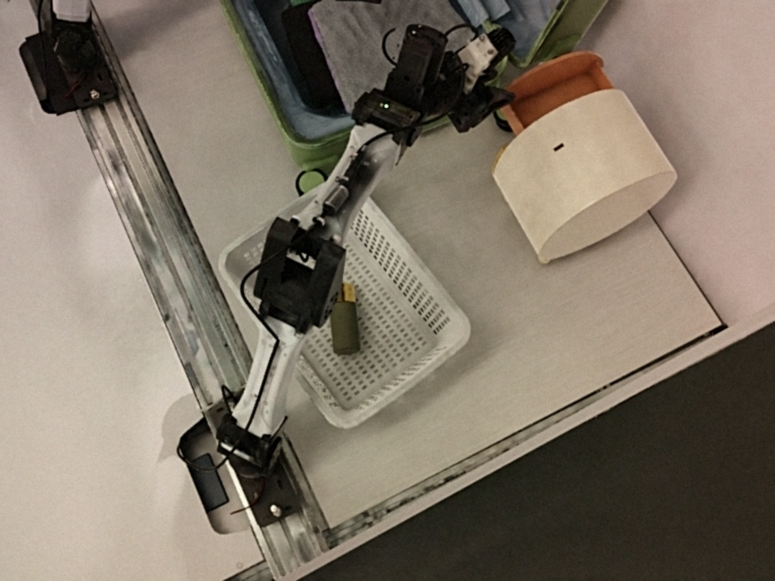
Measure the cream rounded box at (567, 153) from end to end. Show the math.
Physical size: about 23.5 cm
Edge pixels: (503, 195), (635, 110)
Size in the image = sqrt((635 - 503)^2 + (195 - 110)^2) = 157 px
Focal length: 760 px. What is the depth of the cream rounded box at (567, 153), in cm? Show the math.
Depth = focal length * physical size / size in the image = 760 * 23.5 / 157 = 113.8 cm
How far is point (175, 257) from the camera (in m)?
1.290
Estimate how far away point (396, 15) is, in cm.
133.5
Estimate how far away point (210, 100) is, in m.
1.404
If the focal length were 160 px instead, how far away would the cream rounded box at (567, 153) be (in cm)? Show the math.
Depth = focal length * physical size / size in the image = 160 * 23.5 / 157 = 23.9 cm
